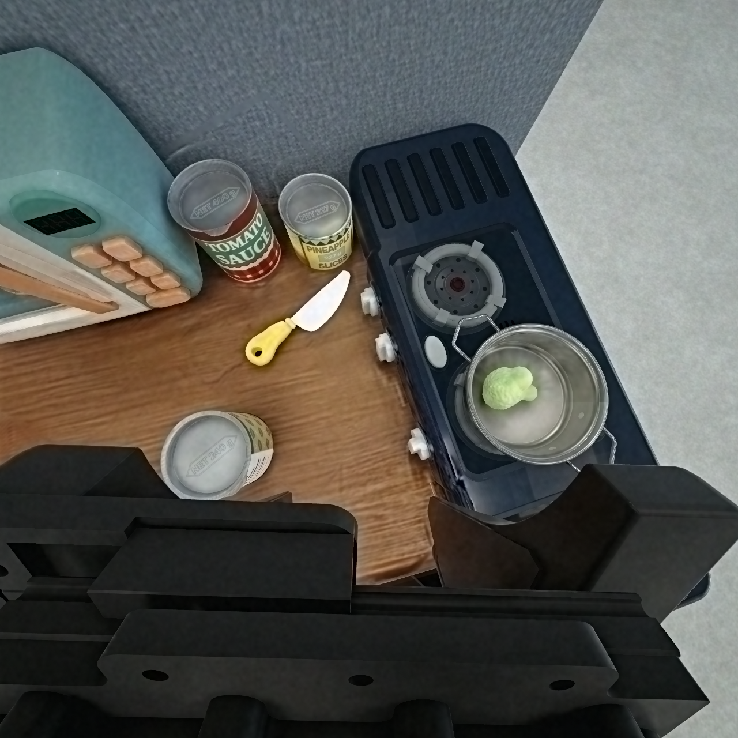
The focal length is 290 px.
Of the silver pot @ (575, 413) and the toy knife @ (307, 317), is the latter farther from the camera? Yes.
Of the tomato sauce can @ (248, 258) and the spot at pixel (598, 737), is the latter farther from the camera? No.
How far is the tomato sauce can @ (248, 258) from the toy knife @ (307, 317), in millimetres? 73 mm.
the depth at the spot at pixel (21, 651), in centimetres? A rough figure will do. 3 cm.
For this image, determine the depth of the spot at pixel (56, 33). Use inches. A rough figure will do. 7 in.
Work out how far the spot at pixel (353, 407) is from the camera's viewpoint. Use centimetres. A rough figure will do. 28 cm.
